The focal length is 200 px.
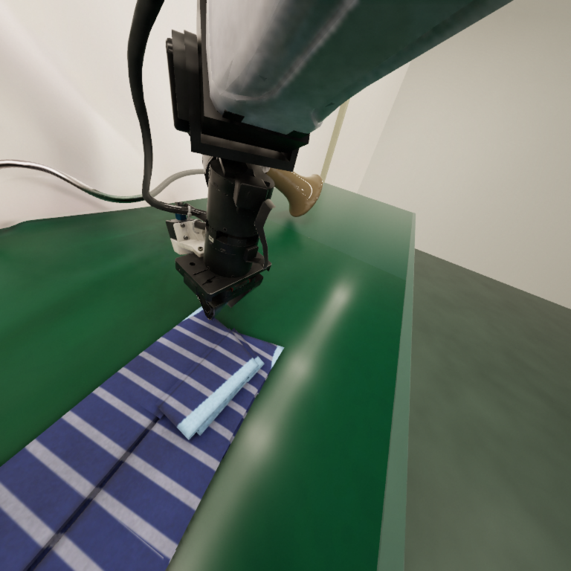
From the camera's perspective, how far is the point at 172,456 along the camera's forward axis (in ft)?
0.615

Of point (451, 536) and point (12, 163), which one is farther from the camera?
point (451, 536)

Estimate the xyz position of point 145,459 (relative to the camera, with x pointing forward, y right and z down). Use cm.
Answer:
(18.2, -12.9, 16.1)

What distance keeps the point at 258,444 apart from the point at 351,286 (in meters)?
0.389

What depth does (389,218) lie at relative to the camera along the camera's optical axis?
1.166 m

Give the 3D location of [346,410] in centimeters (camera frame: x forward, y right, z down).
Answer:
(26.3, 8.1, 16.7)

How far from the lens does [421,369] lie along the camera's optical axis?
1.316 metres

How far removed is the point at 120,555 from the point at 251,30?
0.305 m

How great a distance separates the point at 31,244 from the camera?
14.90 inches

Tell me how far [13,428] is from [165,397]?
0.129 meters

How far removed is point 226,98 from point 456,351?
2052 mm

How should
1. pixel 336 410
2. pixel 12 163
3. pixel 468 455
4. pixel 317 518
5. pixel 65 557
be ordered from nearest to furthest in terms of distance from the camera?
pixel 65 557 < pixel 317 518 < pixel 336 410 < pixel 12 163 < pixel 468 455

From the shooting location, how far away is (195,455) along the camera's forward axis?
0.191 m

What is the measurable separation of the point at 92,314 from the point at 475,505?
1.480 metres

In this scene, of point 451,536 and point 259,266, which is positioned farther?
point 451,536

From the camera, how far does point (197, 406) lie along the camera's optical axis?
0.216 m

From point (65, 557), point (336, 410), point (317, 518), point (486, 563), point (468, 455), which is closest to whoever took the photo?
point (65, 557)

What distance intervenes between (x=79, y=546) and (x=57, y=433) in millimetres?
92

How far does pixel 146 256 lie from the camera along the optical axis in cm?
42.2

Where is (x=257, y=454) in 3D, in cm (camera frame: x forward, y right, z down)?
(20.9, -3.0, 17.9)

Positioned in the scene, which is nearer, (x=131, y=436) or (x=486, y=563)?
(x=131, y=436)

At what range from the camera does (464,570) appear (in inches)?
26.62

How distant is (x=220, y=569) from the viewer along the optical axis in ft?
0.497
